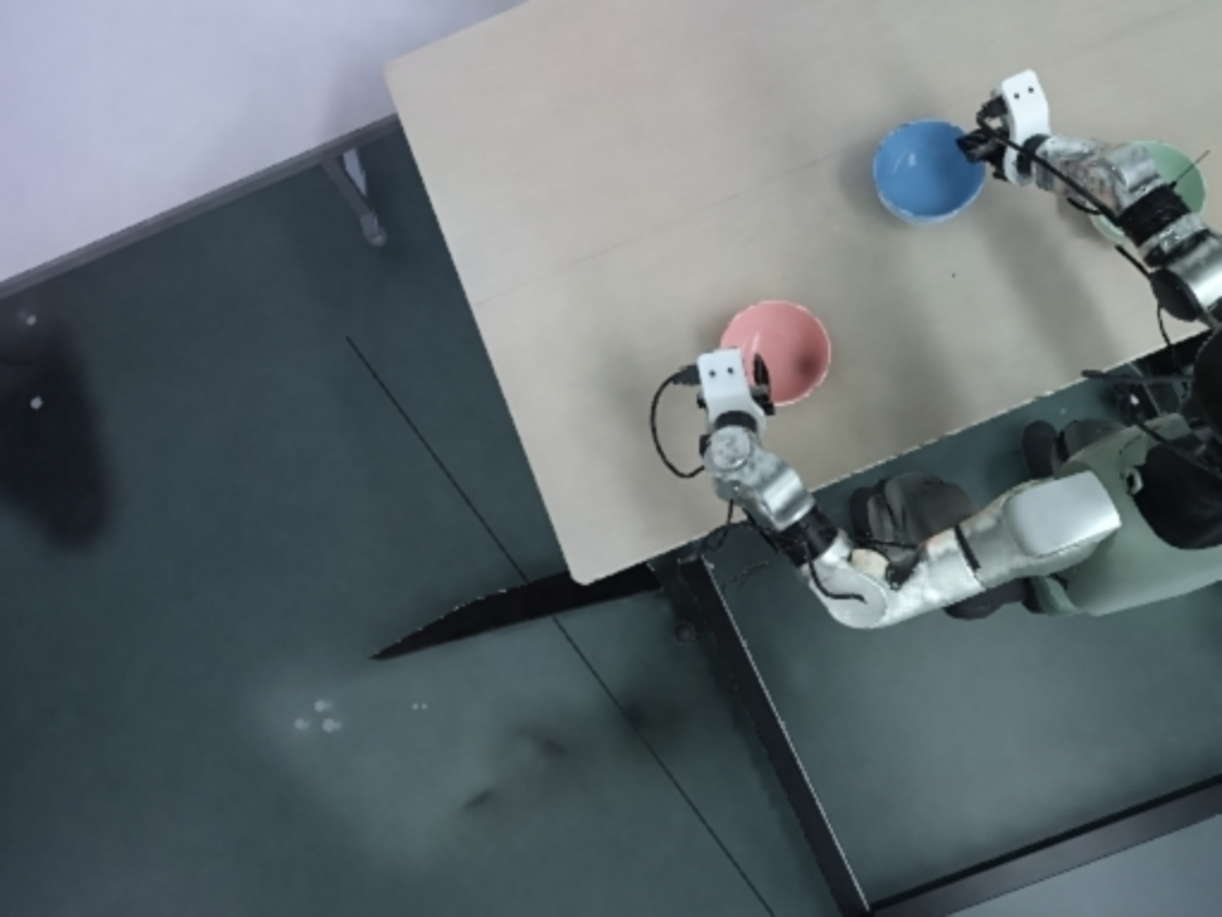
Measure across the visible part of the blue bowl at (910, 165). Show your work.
True span ≈ 12.8 cm
Edge pixels: (899, 126), (953, 214)
Span in the image = sqrt((953 - 899)^2 + (214 - 126)^2) = 103 px
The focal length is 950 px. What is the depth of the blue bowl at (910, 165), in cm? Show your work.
Depth = focal length * true span / span in the image = 950 * 12.8 / 103 = 118.1 cm
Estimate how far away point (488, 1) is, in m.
1.58
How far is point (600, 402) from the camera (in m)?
1.22
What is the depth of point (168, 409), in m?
2.14
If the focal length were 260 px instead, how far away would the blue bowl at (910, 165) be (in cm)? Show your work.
Depth = focal length * true span / span in the image = 260 * 12.8 / 103 = 32.3 cm
